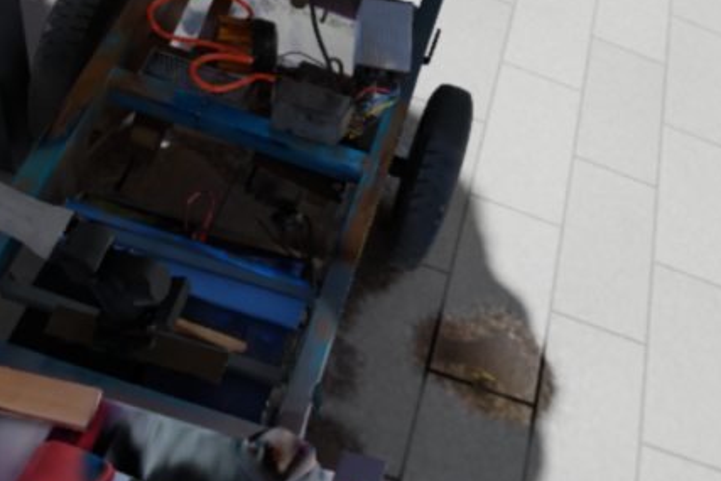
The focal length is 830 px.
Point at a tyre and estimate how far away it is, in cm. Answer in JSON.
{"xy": [434, 154], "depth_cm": 186.9}
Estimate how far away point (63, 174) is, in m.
1.61
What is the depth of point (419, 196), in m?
1.88
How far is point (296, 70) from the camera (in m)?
2.12
